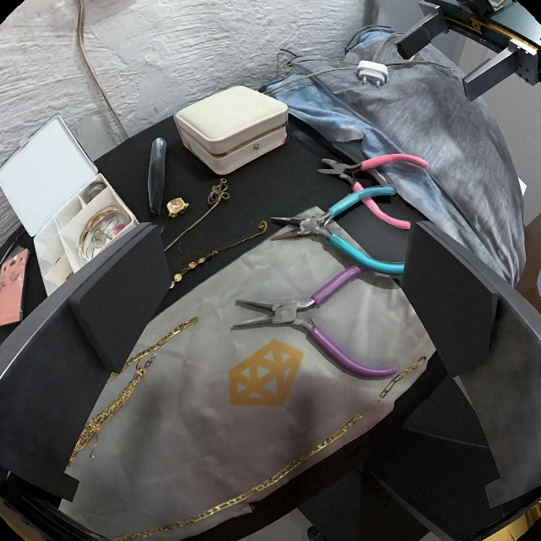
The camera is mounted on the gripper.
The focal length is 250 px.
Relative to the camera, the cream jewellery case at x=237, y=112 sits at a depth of 9 in.
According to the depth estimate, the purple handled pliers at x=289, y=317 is 7 in from the camera.
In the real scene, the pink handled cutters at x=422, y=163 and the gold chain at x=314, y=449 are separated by 10 in, point to point.
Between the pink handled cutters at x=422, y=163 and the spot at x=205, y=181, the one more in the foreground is the pink handled cutters at x=422, y=163.
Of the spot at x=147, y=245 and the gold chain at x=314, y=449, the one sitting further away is the gold chain at x=314, y=449.
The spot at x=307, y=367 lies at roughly 6 in from the camera.
